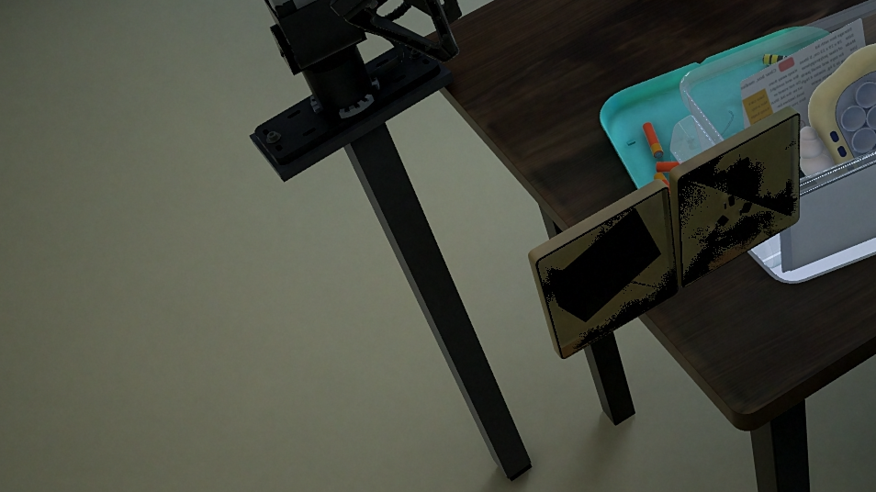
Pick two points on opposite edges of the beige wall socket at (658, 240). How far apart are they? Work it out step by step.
Actual size ≈ 17.5 cm
Endpoints: (542, 307), (799, 159)
Size in pixels = √((799 − 542)² + (307 − 159)²) = 297 px
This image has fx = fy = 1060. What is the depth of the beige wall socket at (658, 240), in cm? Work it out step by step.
Depth = focal length × actual size ÷ size in pixels = 1060 × 17.5 ÷ 297 = 62.5 cm
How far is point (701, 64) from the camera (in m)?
1.04
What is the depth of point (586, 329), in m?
0.62
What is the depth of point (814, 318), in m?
0.84
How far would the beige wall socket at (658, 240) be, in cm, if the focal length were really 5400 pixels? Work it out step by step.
Depth = focal length × actual size ÷ size in pixels = 5400 × 17.5 ÷ 297 = 318.2 cm
